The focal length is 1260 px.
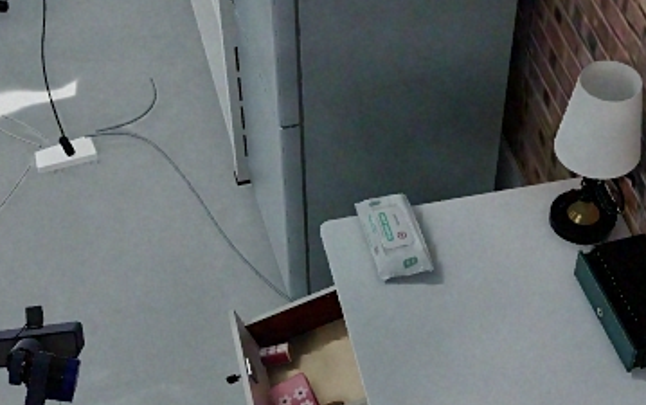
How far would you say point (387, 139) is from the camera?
295.3 centimetres

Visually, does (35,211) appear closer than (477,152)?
No

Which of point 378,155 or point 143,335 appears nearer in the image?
point 378,155

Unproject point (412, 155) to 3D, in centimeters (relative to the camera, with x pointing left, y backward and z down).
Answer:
(-21.6, -301.9, -11.2)

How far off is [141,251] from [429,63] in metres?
1.072

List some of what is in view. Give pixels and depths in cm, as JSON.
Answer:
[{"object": "dark box", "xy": [616, 274], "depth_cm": 234.5}, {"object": "table lamp", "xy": [598, 132], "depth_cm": 227.2}]

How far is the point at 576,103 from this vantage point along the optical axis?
2280mm

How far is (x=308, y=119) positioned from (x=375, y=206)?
1.293 ft

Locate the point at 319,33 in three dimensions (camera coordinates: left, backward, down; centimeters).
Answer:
(0.8, -265.7, -35.6)

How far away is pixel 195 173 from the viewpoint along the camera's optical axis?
364.6 centimetres

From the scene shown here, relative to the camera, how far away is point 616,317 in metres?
2.293

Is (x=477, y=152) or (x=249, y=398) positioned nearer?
(x=249, y=398)

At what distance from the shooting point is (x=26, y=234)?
11.491ft

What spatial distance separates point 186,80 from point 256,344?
142.1cm

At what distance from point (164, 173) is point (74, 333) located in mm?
1672

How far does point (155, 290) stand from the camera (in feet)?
11.011

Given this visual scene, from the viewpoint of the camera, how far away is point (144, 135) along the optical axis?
3757 millimetres

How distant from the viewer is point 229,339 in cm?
324.2
